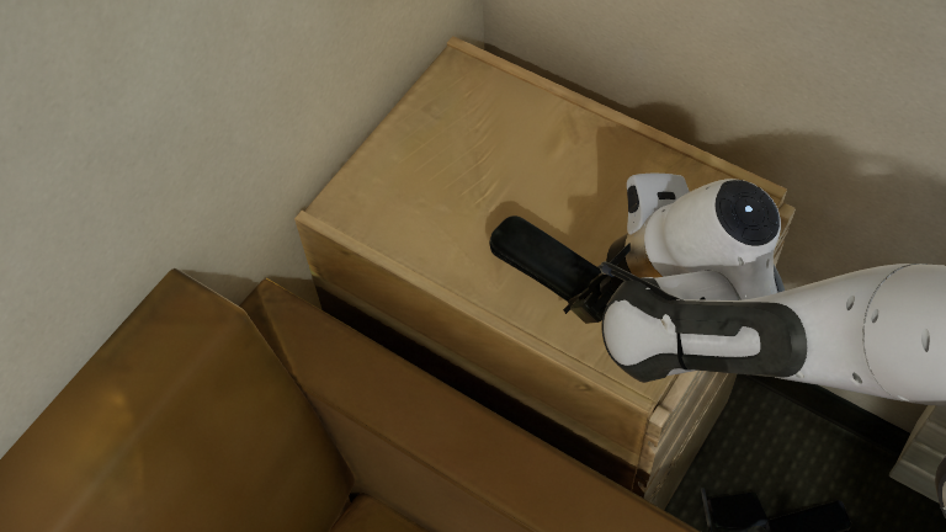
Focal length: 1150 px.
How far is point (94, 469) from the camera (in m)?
1.27
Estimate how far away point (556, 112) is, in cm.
165.7
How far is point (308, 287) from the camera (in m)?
1.75
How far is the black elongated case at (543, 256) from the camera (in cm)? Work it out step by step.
Physical size ≈ 5.6 cm
Endpoints: (531, 277), (555, 239)
Apparent size = sqrt((555 - 531)^2 + (277 - 239)^2) = 45 px
Distance = focal length * physical size / apparent size = 1150 * 5.6 / 45 = 143.1 cm
